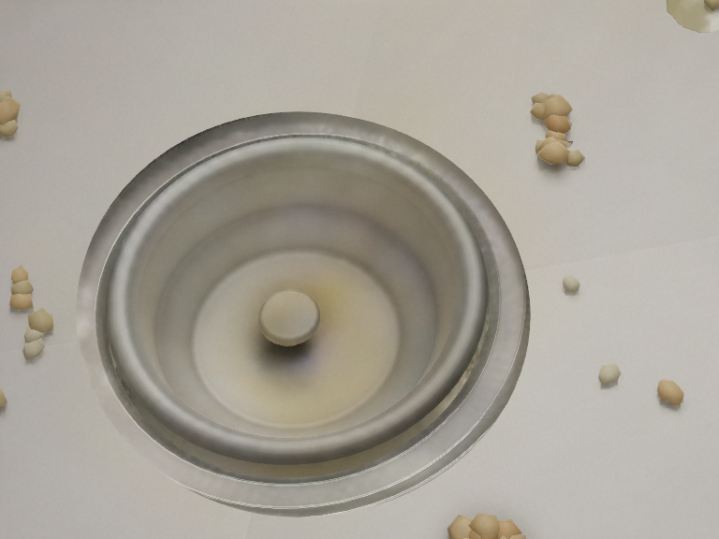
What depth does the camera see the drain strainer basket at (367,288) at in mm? 615 mm
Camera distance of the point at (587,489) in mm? 565 mm
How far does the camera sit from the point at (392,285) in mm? 614 mm
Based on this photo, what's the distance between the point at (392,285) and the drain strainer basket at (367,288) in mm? 6 mm
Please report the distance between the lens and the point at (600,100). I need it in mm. 607 mm
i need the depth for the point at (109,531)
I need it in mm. 560 mm
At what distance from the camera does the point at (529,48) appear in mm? 613 mm
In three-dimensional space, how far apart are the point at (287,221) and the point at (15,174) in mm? 60 mm
